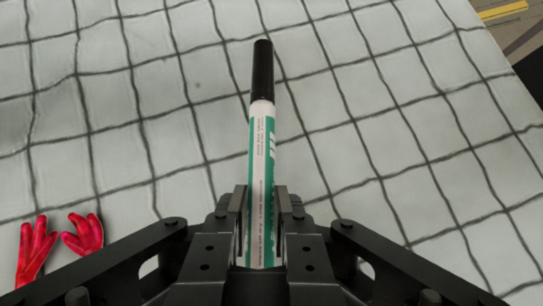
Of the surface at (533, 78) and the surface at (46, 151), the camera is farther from the surface at (533, 78).
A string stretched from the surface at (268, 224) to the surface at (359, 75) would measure 147 mm.
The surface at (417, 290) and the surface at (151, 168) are 178 mm apart.
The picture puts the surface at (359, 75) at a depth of 227 mm.
